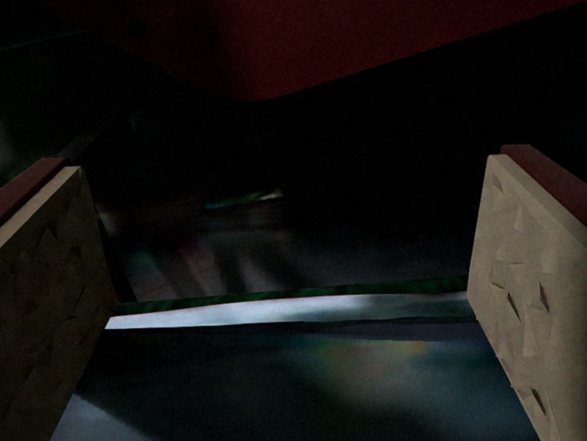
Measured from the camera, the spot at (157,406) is 7 centimeters away.
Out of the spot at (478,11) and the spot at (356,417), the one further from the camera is the spot at (478,11).
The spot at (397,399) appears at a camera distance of 7 centimeters.
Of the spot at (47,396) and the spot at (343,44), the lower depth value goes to the spot at (47,396).
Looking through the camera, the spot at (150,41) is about 36 centimeters away.
